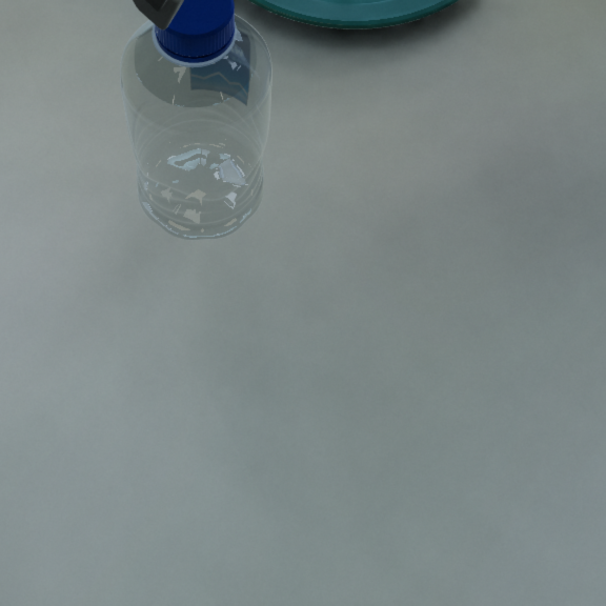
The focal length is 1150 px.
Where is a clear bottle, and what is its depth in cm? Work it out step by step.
Pixel: (182, 177)
Opposite edges: (128, 133), (269, 123)
Apparent span = sqrt((269 - 128)**2 + (133 - 123)**2) = 141 px
Physical span ~ 5.8 cm
Depth = focal length * physical span / apparent span = 1150 * 5.8 / 141 = 47.3 cm
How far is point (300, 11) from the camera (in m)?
0.57
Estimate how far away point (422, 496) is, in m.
0.48
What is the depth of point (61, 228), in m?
0.54
